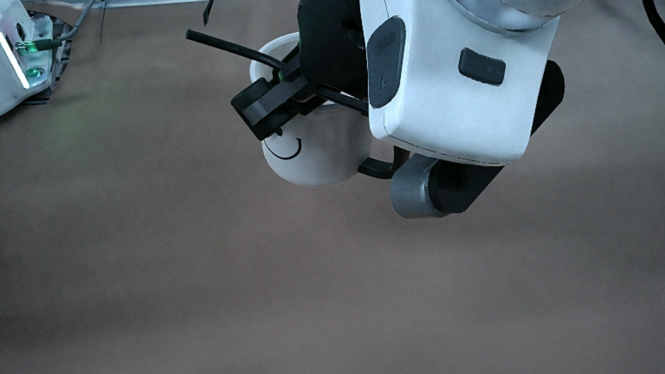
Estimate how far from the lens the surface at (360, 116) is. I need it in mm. The distance from the camera to the surface at (360, 116) is 395 mm.
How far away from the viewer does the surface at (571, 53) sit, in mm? The surface at (571, 53) has a depth from the camera of 737 mm.
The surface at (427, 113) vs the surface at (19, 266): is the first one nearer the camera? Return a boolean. True
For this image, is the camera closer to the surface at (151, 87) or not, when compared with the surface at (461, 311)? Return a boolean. False
